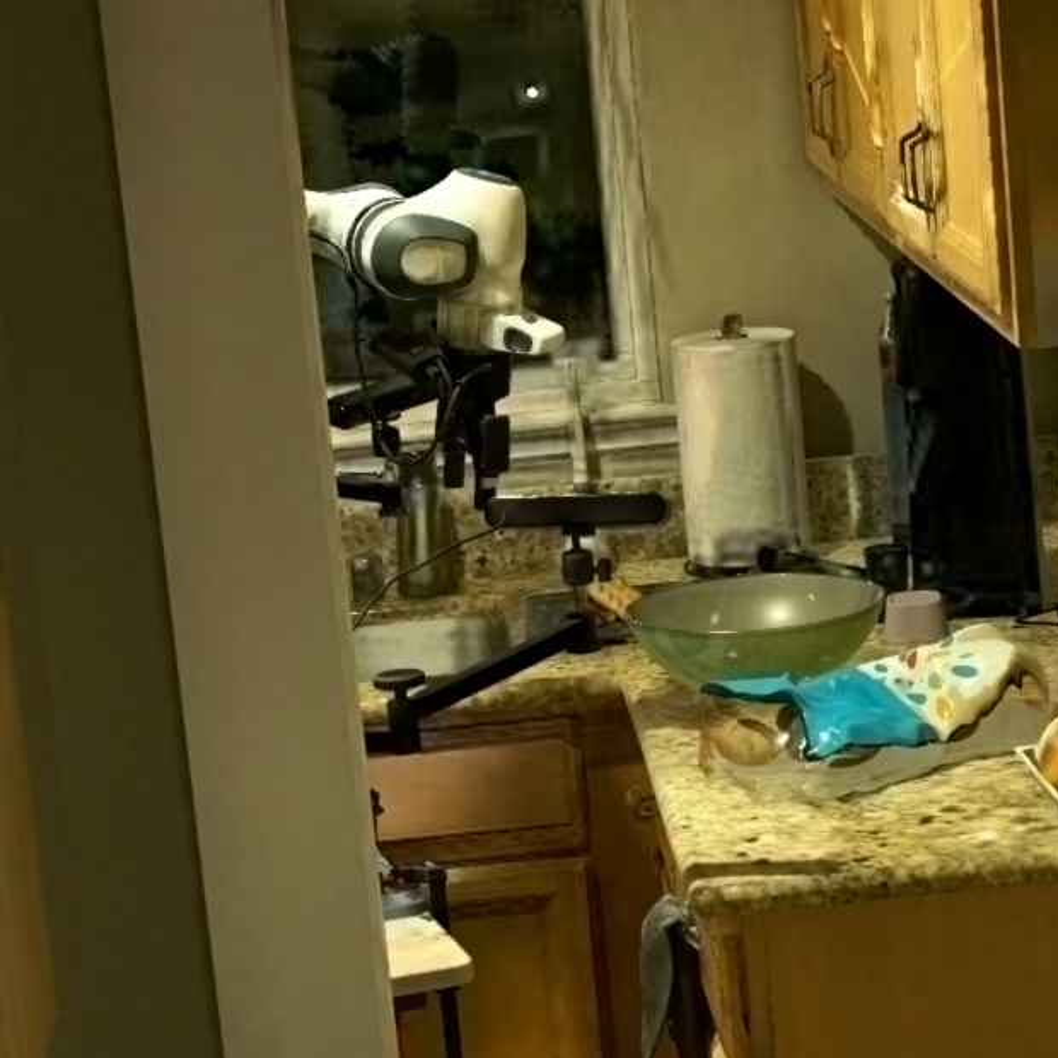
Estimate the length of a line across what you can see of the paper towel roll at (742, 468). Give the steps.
True size ≈ 29.2 cm
Endpoints: (732, 339), (751, 566)
Size in the image = √((751 − 732)² + (566 − 339)²) = 228 px
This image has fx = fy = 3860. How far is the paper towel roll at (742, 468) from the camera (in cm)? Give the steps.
Distance = focal length × true size / size in the image = 3860 × 29.2 / 228 = 494.4 cm
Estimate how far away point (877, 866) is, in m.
3.629
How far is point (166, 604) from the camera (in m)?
2.093
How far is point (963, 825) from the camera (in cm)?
373.9
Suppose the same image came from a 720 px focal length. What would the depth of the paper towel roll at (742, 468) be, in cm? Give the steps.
Distance = focal length × true size / size in the image = 720 × 29.2 / 228 = 92.2 cm
